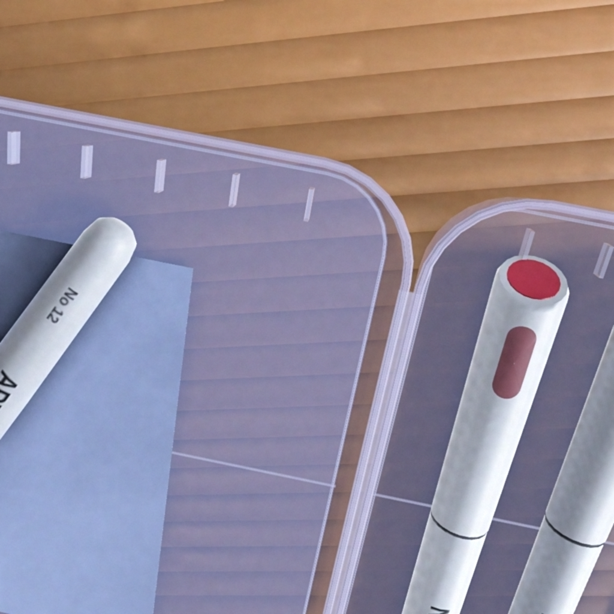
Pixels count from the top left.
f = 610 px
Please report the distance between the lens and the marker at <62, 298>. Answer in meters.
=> The camera is 0.114 meters from the marker at <62, 298>.
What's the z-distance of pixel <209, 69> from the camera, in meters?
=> Looks like 0.111 meters.
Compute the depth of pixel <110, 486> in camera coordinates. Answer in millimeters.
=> I'd say 140 millimeters.
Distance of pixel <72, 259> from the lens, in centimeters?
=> 11.2 centimeters from the camera.
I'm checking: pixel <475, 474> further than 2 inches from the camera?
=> yes
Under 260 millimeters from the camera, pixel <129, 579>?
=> yes
